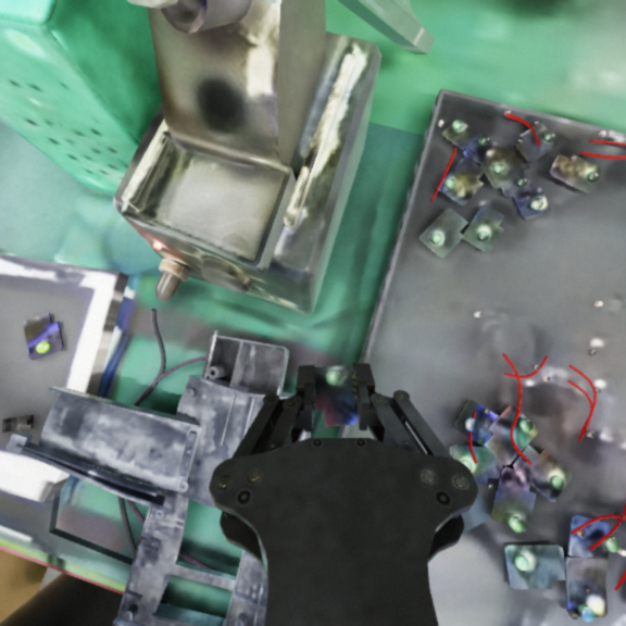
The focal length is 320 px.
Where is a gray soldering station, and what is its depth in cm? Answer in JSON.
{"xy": [276, 119], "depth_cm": 13.3}
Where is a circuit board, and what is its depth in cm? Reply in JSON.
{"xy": [35, 333], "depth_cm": 23.2}
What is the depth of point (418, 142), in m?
0.265
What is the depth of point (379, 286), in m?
0.246
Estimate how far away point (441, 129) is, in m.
0.258
